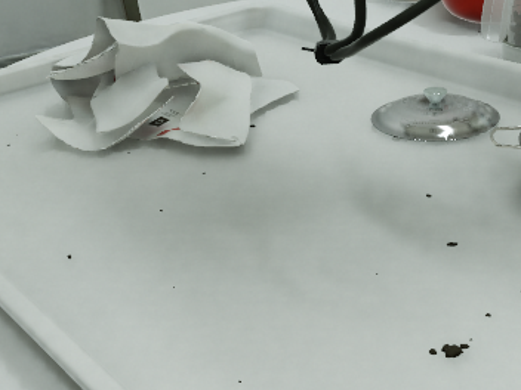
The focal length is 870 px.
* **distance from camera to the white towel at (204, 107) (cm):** 65.0
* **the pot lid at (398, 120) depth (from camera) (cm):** 63.7
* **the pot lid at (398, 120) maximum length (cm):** 9.6
